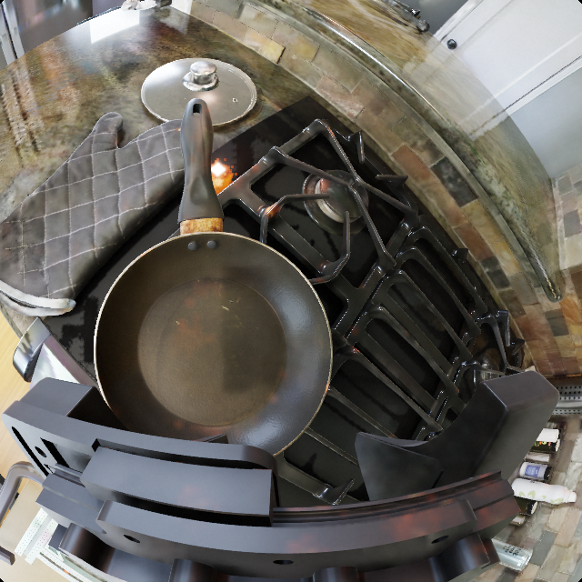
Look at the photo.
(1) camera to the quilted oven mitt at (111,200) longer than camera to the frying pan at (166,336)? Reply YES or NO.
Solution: YES
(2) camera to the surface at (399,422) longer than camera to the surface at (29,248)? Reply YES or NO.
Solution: YES
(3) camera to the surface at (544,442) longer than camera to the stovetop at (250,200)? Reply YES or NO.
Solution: YES
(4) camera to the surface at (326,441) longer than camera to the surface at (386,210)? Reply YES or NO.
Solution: NO
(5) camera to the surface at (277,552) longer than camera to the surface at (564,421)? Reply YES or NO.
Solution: NO
